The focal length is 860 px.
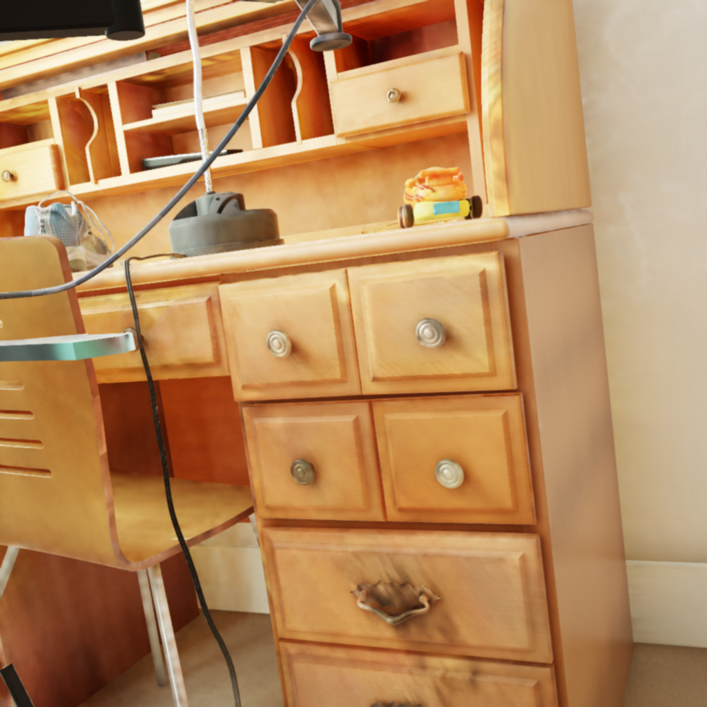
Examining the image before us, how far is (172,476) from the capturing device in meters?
1.739

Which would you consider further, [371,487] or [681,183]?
[681,183]

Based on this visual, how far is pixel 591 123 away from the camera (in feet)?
4.417

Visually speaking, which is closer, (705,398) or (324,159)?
(705,398)

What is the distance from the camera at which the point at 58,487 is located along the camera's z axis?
102.8cm

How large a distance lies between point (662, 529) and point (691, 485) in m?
0.090

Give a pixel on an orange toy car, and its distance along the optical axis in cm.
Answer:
[432,190], 99.6 cm

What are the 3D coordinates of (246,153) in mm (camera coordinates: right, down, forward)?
(-173, -323, 1391)

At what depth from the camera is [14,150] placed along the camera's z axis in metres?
1.592

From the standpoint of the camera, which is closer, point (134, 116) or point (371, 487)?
point (371, 487)

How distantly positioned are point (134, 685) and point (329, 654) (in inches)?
24.49

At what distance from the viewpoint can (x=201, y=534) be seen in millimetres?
1130

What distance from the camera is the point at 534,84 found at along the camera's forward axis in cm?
102.1

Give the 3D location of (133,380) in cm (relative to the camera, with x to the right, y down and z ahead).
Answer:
(-28.5, 3.4, 111.5)

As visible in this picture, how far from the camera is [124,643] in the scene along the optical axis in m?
1.585

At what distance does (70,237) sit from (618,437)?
0.914m

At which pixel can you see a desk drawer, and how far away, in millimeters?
[378, 324], 937 millimeters

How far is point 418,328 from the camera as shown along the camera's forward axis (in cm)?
89.7

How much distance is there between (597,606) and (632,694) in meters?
0.240
